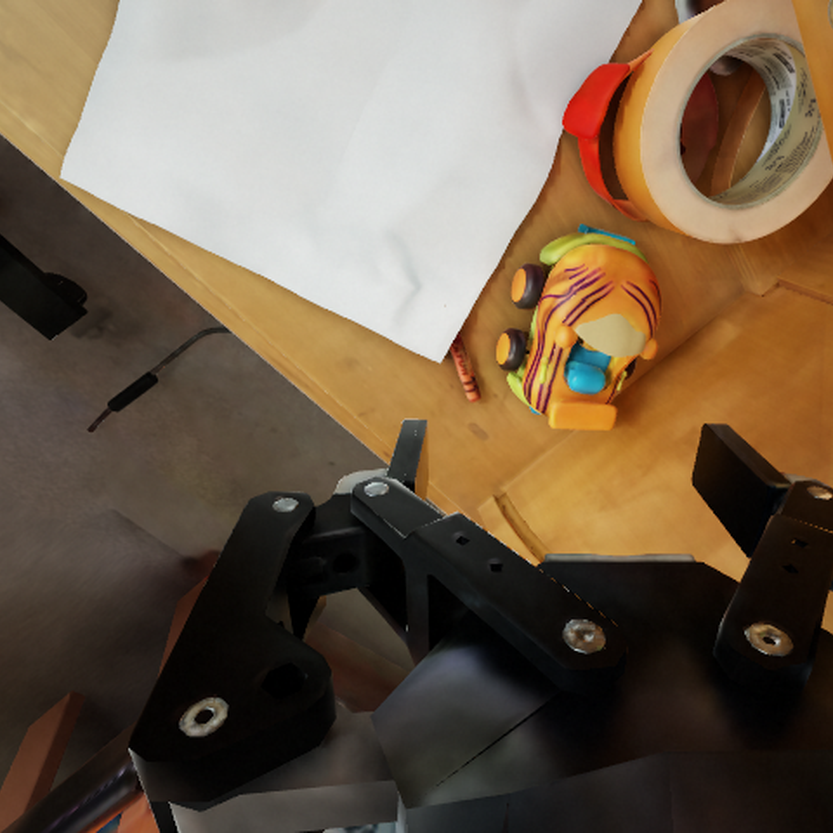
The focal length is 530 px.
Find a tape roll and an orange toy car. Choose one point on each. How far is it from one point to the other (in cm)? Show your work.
Tape roll: pixel (672, 198), depth ≈ 29.4 cm
Orange toy car: pixel (609, 304), depth ≈ 31.1 cm
Offset in the image plane ≈ 6.2 cm
Depth offset = 31.1 − 29.4 = 1.7 cm
Straight-line distance = √(offset in the image plane² + depth offset²) = √(6.2² + 1.7²) = 6.4 cm
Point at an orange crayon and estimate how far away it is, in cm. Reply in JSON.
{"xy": [465, 379], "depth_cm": 36.6}
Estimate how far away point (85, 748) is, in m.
1.415
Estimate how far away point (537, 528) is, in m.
0.379
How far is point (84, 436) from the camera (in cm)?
103.3
